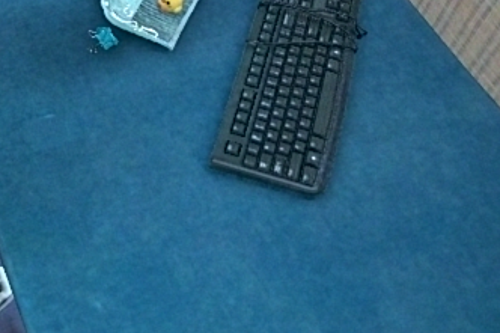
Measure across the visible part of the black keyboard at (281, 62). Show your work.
Actual span: about 15.5 cm
Edge pixels: (244, 52), (350, 82)
Span in the image = sqrt((350 - 244)^2 + (82 - 52)^2) = 110 px
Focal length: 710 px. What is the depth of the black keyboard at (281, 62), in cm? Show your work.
Depth = focal length * actual span / span in the image = 710 * 15.5 / 110 = 100.0 cm
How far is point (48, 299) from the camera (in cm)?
79.5
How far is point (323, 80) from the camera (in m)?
0.983
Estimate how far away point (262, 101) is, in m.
0.950
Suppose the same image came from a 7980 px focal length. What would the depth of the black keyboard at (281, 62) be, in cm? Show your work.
Depth = focal length * actual span / span in the image = 7980 * 15.5 / 110 = 1124.5 cm
